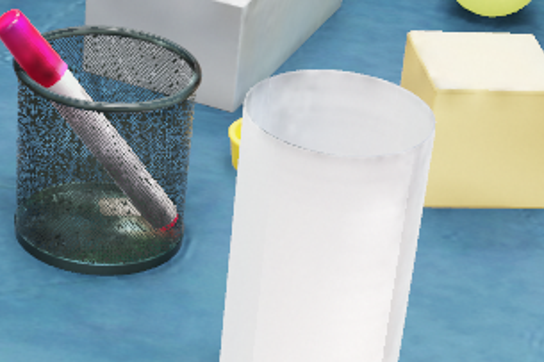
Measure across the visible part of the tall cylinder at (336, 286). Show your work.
Actual span ≈ 7.3 cm
Edge pixels: (228, 276), (408, 293)
Span in the image = √((408 - 228)² + (293 - 276)²) = 181 px
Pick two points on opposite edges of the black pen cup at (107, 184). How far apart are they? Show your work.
Actual span ≈ 12.6 cm
Edge pixels: (107, 27), (107, 276)
Span in the image = 276 - 27 = 249 px
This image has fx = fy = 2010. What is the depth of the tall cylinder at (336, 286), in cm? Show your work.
Depth = focal length · actual span / span in the image = 2010 · 7.3 / 181 = 81.1 cm
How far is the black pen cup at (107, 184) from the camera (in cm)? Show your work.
Depth = focal length · actual span / span in the image = 2010 · 12.6 / 249 = 101.7 cm
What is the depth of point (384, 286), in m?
0.798
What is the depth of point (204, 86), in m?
1.140
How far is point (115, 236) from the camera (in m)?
1.009
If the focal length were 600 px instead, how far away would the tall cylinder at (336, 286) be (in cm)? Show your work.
Depth = focal length · actual span / span in the image = 600 · 7.3 / 181 = 24.2 cm
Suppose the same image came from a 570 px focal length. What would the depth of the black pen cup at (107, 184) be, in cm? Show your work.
Depth = focal length · actual span / span in the image = 570 · 12.6 / 249 = 28.8 cm
